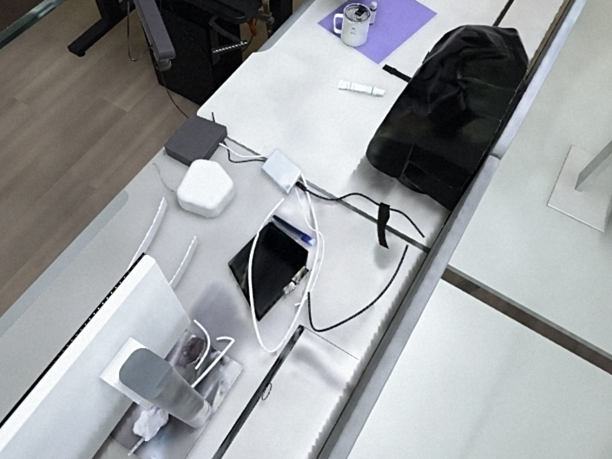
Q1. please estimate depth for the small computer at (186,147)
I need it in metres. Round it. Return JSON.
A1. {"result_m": 1.4}

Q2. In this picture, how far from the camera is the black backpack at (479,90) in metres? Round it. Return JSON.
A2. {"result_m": 1.1}

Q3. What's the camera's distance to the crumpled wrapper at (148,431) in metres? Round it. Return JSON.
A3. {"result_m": 1.1}

